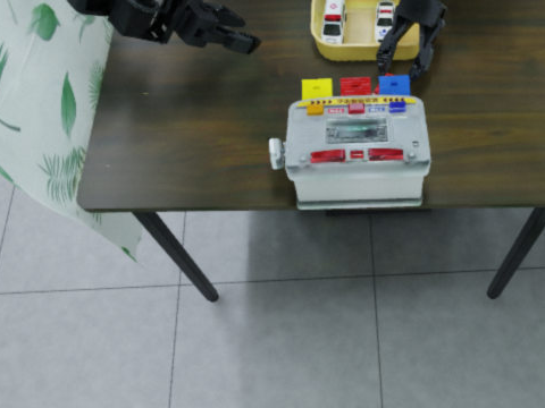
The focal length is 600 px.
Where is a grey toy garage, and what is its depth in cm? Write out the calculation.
Position in the image: (325, 132)
Edges: (283, 146), (427, 139)
Size in pixels = sqrt((427 - 283)^2 + (146 - 139)^2) = 144 px
Real size: about 23.8 cm
Depth = focal length * real size / size in pixels = 600 * 23.8 / 144 = 99.2 cm
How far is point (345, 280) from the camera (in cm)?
182.3
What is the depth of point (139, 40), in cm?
131.8
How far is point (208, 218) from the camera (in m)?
1.943
